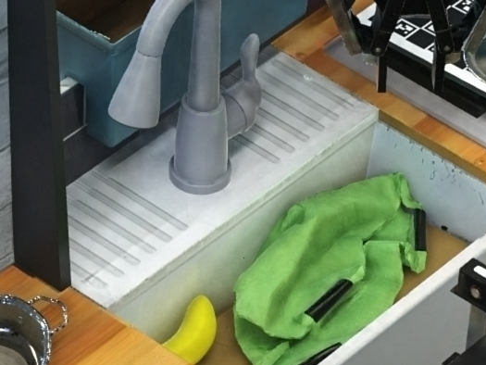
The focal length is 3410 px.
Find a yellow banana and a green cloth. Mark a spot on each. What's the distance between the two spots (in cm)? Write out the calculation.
Yellow banana: pixel (193, 334), depth ~ 266.3 cm
Green cloth: pixel (291, 291), depth ~ 269.3 cm
Difference across the image ~ 8.2 cm
Depth difference = 269.3 - 266.3 = 3.0 cm
Straight-line distance = sqrt(difference across the image**2 + depth difference**2) = sqrt(8.2**2 + 3.0**2) = 8.7 cm
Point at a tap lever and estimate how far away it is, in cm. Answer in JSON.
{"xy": [249, 85], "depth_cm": 268.2}
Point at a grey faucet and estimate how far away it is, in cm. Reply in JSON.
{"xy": [136, 105], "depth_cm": 252.2}
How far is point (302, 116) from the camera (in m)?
2.757
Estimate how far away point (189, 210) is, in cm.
266.4
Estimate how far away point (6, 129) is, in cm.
250.9
